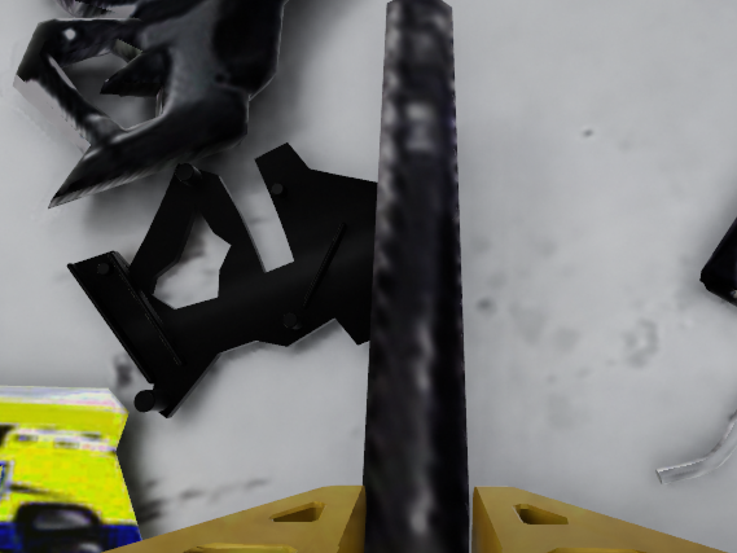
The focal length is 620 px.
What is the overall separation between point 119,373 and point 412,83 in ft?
0.30

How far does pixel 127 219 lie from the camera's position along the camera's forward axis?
0.15 m

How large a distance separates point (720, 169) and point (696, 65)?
2.4 centimetres

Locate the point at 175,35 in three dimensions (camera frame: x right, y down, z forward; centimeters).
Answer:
(-4.0, -5.0, 13.3)

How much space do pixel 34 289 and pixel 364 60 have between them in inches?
3.70

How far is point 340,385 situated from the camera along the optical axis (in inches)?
5.23

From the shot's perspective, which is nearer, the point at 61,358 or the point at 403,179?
the point at 403,179

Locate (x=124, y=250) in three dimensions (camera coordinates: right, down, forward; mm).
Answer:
(-56, -6, 149)

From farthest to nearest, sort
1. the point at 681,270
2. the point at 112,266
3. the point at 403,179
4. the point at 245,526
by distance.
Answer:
the point at 112,266
the point at 681,270
the point at 403,179
the point at 245,526

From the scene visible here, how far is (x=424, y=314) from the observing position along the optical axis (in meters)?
0.09

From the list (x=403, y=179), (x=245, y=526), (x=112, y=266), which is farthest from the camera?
(x=112, y=266)

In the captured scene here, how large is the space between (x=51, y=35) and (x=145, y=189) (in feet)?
0.12

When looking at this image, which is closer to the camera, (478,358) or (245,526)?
(245,526)

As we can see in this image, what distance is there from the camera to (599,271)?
12.6 cm

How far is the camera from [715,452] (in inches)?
4.42

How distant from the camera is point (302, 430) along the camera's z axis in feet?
0.43

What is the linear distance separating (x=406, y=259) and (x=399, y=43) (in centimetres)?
3.8

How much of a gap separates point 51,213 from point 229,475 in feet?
0.25

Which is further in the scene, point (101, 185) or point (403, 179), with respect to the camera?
point (101, 185)

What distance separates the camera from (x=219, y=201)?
0.14 meters

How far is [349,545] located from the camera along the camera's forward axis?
71 mm

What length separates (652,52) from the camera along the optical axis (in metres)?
0.13

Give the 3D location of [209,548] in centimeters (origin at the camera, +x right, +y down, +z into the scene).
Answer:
(-1.6, 2.7, 6.4)
